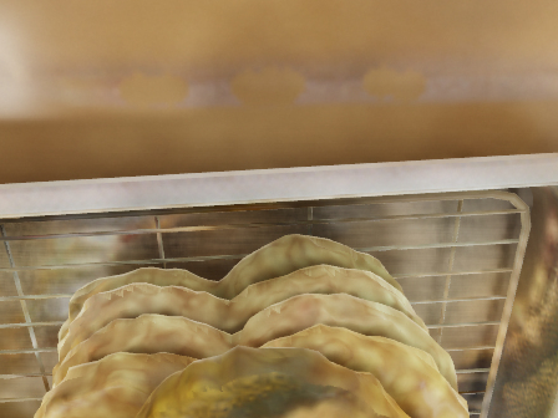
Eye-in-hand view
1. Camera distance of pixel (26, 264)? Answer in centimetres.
20.6 centimetres.
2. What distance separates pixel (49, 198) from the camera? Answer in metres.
0.154 metres.
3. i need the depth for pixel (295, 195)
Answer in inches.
6.4 inches.
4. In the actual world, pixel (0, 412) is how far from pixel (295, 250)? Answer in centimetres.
15.8 centimetres.
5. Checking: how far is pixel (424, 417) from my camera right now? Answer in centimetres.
15.0 centimetres.
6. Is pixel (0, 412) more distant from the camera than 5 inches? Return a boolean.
True
